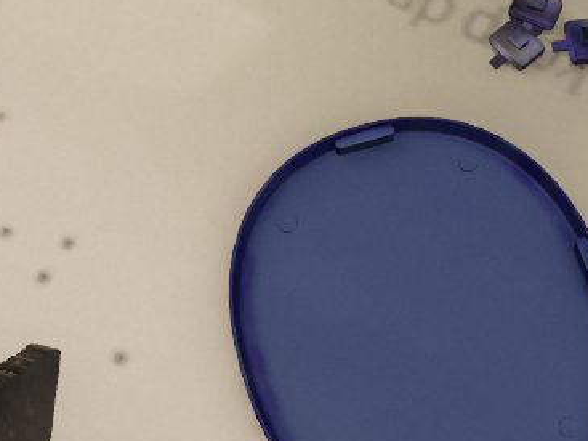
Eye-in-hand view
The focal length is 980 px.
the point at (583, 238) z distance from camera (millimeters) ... 182
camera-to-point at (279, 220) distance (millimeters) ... 190
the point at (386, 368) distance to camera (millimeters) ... 178
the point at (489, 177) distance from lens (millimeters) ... 192
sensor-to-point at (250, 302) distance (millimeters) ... 185
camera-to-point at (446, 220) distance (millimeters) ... 189
